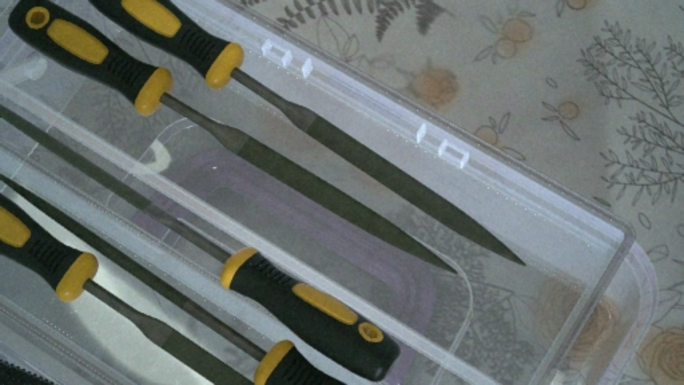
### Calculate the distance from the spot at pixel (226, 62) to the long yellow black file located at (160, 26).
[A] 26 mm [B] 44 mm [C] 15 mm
[A] 26 mm

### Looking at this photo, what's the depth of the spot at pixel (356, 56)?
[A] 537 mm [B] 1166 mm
[A] 537 mm

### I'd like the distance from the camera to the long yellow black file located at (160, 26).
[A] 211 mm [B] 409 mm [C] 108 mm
[B] 409 mm

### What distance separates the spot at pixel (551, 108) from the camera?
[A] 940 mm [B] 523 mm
[B] 523 mm

